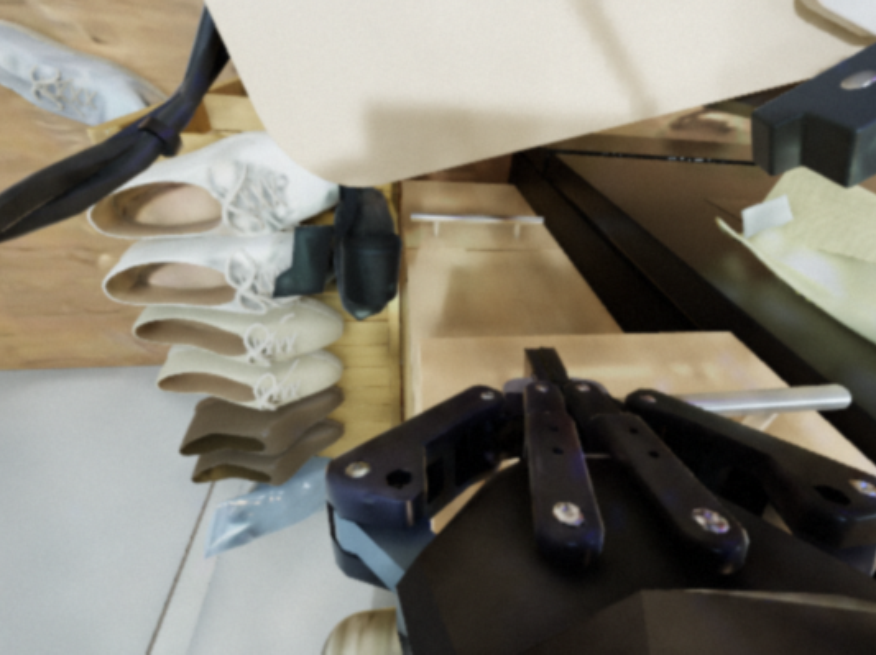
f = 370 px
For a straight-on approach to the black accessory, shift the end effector 14.1 centimetres left and 1.8 centimetres up.
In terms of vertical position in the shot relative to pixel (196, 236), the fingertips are further down.
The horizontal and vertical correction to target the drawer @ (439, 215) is 7.7 centimetres left and 5.3 centimetres up.
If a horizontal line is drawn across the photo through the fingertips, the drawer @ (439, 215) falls above it.
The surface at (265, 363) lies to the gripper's left.
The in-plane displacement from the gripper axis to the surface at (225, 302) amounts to 29.3 centimetres left and 3.1 centimetres down.
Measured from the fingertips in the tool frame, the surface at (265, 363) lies 28.3 centimetres left, 11.8 centimetres down and 25.9 centimetres forward.
